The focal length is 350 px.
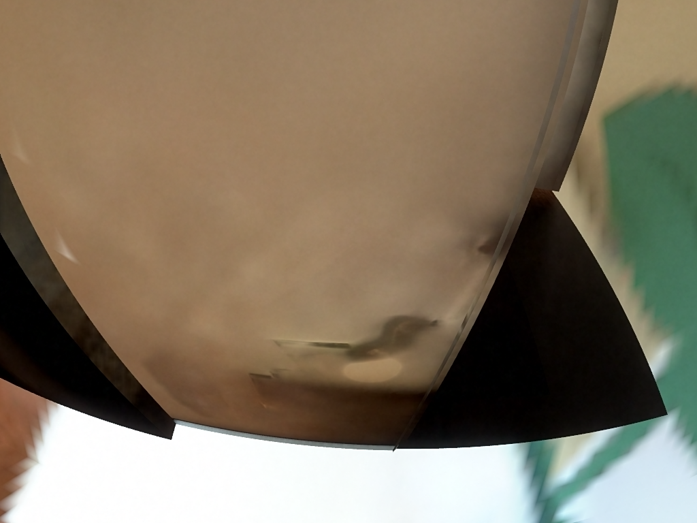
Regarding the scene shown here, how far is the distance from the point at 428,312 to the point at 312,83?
0.55 meters

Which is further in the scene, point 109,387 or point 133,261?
point 109,387

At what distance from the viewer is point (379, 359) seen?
92.9 centimetres

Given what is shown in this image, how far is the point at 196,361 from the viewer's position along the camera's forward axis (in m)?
1.02

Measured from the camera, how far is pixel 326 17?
0.38 meters

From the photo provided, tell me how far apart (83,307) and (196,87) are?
0.84m

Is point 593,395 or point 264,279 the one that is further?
point 593,395

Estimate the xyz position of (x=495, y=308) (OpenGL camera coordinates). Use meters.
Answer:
(0.983, -0.315, -2.192)

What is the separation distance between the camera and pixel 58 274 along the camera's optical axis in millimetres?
768

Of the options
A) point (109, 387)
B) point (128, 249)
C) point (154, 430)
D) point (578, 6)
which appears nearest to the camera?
point (578, 6)

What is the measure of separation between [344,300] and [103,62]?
0.67m

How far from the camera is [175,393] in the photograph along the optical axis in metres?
1.24

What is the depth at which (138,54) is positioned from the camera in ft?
1.33

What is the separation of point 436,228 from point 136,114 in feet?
1.84

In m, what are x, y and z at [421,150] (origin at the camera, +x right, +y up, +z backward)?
(0.112, 0.171, -0.515)

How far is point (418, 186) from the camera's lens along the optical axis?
22.07 inches

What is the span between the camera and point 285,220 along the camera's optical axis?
622 millimetres

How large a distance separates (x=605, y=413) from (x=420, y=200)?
2.04 metres

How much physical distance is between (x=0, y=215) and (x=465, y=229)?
1037 mm

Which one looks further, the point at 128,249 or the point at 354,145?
the point at 128,249

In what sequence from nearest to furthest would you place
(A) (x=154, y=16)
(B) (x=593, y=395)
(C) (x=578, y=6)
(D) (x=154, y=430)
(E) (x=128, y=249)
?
(C) (x=578, y=6) → (A) (x=154, y=16) → (E) (x=128, y=249) → (D) (x=154, y=430) → (B) (x=593, y=395)

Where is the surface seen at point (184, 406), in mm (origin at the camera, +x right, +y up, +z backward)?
(-714, -634, -1331)

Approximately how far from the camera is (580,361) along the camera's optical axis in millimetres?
1879
